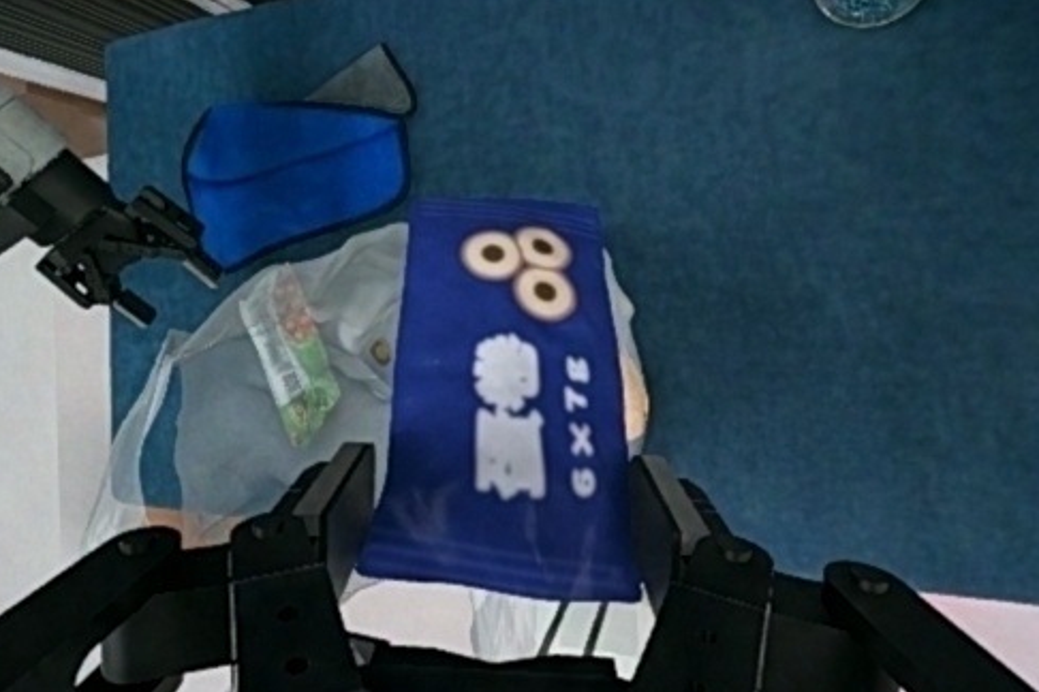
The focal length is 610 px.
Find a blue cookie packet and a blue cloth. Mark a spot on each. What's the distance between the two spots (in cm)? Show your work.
Blue cookie packet: at (548, 477), depth ≈ 13.8 cm
Blue cloth: at (332, 161), depth ≈ 67.7 cm
Gap across the image ≈ 25.6 cm
Depth gap = 67.7 − 13.8 = 53.9 cm
Total distance = √(gap across the image² + depth gap²) = √(25.6² + 53.9²) = 59.7 cm
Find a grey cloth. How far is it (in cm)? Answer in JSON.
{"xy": [373, 69], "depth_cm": 66.4}
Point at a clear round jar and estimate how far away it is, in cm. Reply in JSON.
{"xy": [854, 7], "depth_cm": 48.4}
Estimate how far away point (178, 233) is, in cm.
52.1
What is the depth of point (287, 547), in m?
0.097
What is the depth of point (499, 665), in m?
0.076
